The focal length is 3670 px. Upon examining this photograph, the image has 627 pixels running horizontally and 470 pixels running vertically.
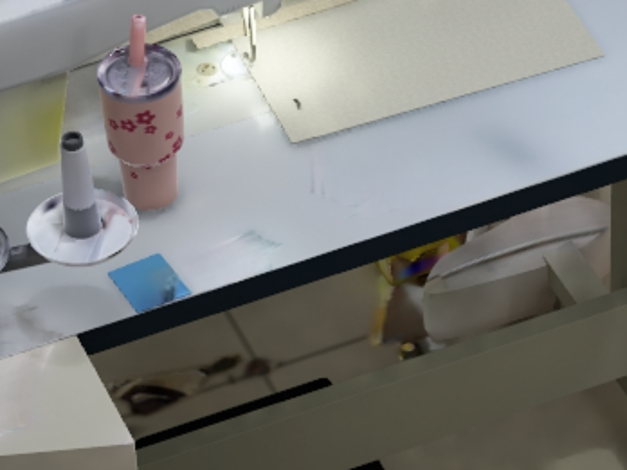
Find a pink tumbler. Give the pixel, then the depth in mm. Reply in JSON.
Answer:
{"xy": [145, 166], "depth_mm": 4110}

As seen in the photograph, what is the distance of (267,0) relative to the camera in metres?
4.249

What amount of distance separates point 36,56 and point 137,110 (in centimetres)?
16.7

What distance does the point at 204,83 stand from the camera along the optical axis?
4.329 m

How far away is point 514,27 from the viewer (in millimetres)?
4371

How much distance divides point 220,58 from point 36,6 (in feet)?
1.072

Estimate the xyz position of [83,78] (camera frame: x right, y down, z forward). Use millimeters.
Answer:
(-272, -186, 4347)

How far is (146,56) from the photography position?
4.086m

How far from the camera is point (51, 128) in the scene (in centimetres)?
421.4

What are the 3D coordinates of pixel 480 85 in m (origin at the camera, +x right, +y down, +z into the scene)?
(0.195, -0.175, 4.297)

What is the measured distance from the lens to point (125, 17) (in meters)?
4.160

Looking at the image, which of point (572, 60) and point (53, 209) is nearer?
point (53, 209)

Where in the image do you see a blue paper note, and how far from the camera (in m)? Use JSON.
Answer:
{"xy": [143, 292], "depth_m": 4.065}

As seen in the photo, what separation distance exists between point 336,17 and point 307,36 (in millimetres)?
50

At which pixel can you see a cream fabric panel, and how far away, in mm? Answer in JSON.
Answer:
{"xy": [332, 83], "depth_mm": 4310}

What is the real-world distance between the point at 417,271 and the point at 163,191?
1030mm

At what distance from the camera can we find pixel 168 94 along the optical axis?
159.24 inches

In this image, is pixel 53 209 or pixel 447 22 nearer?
pixel 53 209

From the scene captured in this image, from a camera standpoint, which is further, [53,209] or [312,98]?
[312,98]

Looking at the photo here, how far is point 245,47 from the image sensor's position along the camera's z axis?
436.4 centimetres
